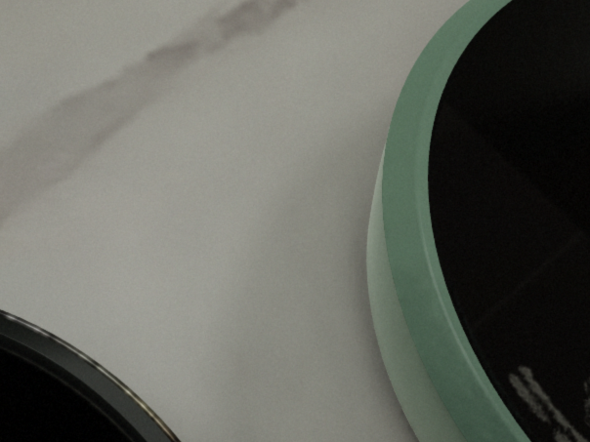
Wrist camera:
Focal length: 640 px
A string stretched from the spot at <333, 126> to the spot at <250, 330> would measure ten centimetres.
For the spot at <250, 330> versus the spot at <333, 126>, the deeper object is the spot at <333, 126>.
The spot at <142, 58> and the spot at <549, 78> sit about nineteen centimetres from each other.
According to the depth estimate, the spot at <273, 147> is twenty-nine centimetres from the camera.
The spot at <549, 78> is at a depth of twenty-two centimetres.
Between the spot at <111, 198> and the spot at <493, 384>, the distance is seventeen centimetres.
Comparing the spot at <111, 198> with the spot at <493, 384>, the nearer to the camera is the spot at <493, 384>.
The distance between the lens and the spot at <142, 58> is thirty-one centimetres.
